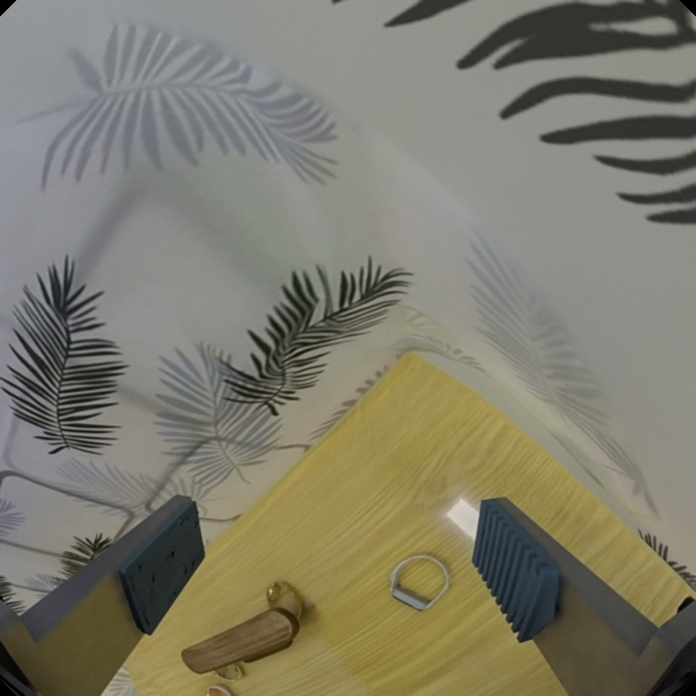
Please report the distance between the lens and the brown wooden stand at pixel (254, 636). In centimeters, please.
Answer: The camera is 29.8 cm from the brown wooden stand at pixel (254, 636).
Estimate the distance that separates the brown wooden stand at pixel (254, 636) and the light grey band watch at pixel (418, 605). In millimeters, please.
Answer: They're about 214 mm apart.
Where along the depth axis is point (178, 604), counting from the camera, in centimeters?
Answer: Its depth is about 44.3 cm.
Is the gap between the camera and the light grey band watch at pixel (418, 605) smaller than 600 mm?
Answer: yes
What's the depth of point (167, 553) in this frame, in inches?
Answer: Estimated at 2.6 in.
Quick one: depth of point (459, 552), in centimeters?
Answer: It's roughly 31.7 cm from the lens.
